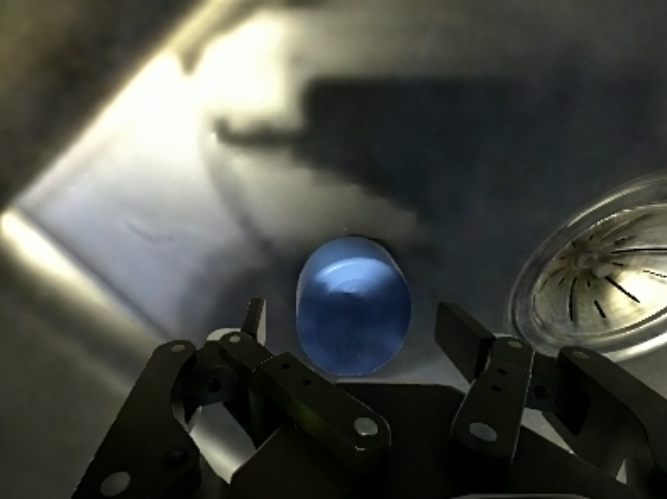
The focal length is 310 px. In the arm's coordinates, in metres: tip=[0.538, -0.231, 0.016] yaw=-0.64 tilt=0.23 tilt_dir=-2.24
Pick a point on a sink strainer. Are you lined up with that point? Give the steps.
Sink strainer: at (618, 249)
Going straight down, the gripper lands at: (345, 301)
Gap right in the picture ≈ 0.170 m
Gap up in the picture ≈ 0.017 m
Picture right, in the arm's axes = (cos(yaw), sin(yaw)) = (cos(-0.64), sin(-0.64)) = (0.802, -0.597)
Picture up, in the arm's axes = (-sin(yaw), cos(yaw)) = (0.597, 0.802)
Move = gap right × picture right + gap up × picture up = 0.170 × (0.802, -0.597) + 0.017 × (0.597, 0.802) = (0.146, -0.088) m
Target = tip + move = (0.538, -0.231) + (0.146, -0.088) = (0.684, -0.319) m
Length of the move = √(0.146² + (-0.088)²) = 0.170 m
Lined up (within 0.02 m)? 0.170 ≥ 0.02, so no
